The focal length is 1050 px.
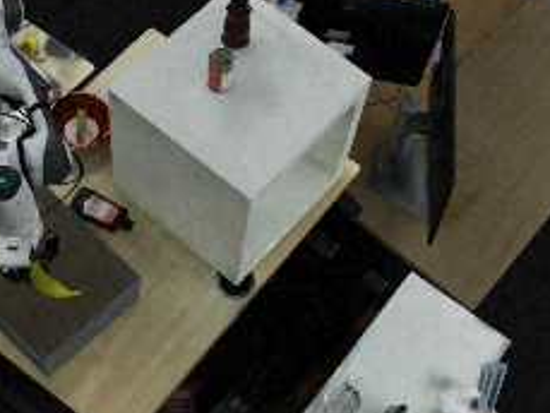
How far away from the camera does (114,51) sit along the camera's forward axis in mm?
3983

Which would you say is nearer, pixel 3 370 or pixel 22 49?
pixel 22 49

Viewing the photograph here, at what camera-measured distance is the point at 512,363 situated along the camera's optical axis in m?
3.54

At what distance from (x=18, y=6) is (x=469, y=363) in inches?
51.31

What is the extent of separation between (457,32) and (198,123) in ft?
4.57

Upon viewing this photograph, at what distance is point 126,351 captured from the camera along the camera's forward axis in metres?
2.34

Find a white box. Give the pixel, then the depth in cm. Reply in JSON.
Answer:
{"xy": [414, 363], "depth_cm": 245.8}

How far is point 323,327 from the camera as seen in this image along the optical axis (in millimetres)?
3021

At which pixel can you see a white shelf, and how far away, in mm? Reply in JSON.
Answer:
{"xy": [183, 147], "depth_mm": 2125}

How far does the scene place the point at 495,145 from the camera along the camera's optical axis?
3051mm

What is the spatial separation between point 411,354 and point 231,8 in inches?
36.07

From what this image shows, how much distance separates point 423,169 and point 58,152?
1.26 m

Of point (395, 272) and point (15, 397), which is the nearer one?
point (15, 397)

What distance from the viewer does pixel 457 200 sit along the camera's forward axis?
2.93 meters

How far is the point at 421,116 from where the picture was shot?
2.72 metres

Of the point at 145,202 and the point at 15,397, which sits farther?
the point at 15,397

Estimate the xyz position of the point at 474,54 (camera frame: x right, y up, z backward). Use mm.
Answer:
(614, 469, -3205)

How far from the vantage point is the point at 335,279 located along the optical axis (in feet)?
11.89

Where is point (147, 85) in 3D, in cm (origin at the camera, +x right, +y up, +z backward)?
(-26.4, 25.3, -218.7)
